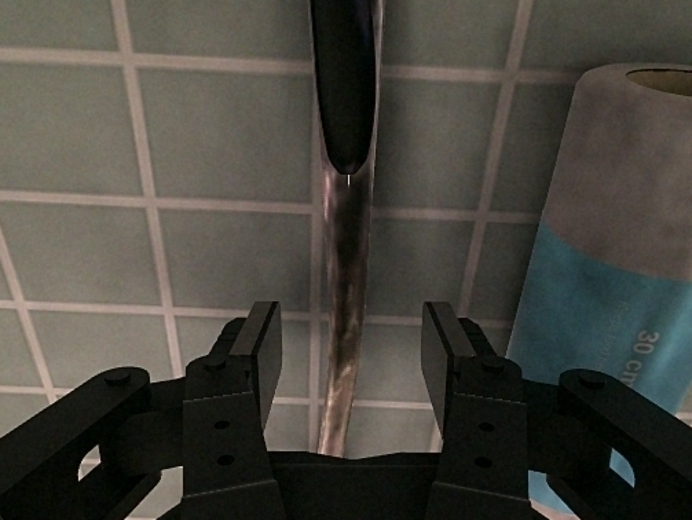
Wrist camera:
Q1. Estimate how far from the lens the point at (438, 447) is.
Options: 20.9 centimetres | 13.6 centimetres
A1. 20.9 centimetres

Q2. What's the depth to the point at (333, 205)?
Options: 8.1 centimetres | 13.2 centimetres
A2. 13.2 centimetres

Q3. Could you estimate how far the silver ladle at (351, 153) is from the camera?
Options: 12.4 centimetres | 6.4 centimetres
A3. 12.4 centimetres

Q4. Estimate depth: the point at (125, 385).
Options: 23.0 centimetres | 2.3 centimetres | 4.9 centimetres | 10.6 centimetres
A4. 10.6 centimetres

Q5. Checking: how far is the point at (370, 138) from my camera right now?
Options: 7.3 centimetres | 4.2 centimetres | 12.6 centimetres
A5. 12.6 centimetres

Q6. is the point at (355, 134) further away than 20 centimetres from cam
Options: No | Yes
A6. No

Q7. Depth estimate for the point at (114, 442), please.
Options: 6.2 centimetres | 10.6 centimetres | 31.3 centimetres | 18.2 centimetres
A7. 10.6 centimetres

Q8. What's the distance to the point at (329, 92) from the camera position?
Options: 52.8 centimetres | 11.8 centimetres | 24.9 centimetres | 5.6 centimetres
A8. 11.8 centimetres

